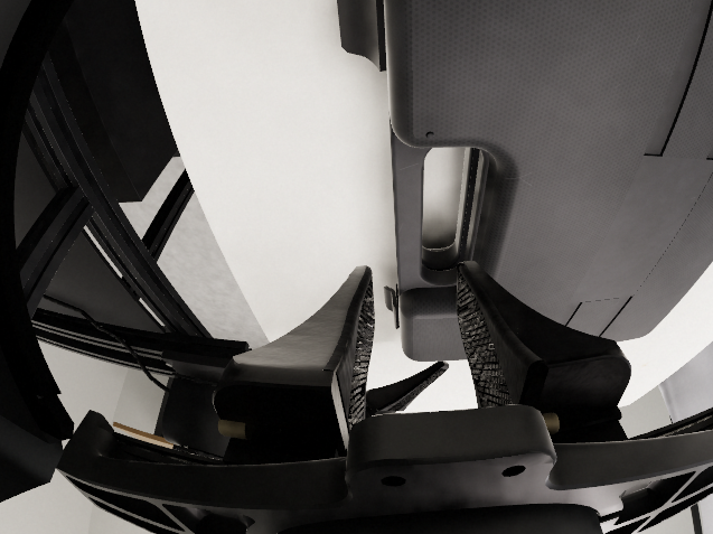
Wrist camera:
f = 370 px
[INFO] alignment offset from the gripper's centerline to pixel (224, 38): 8.8 centimeters to the left and 9.3 centimeters up
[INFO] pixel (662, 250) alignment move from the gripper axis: 14.2 centimeters to the right and 1.0 centimeters down
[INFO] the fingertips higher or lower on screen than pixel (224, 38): lower
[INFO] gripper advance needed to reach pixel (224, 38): 5.8 centimeters
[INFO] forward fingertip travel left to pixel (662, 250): 4.0 centimeters
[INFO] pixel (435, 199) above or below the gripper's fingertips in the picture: above
